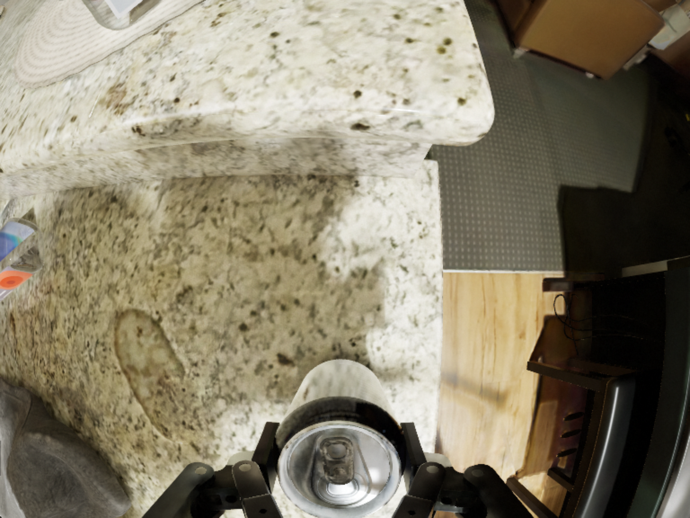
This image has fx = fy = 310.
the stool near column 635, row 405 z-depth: 22 inches
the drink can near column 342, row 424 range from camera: 5 inches
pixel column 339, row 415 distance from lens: 5 inches
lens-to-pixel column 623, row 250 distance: 45 inches
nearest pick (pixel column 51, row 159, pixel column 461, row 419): Pixel column 51, row 159
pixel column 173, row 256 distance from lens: 10 inches
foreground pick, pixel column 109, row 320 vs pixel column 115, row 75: Pixel column 115, row 75
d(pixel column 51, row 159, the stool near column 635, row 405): 50 inches
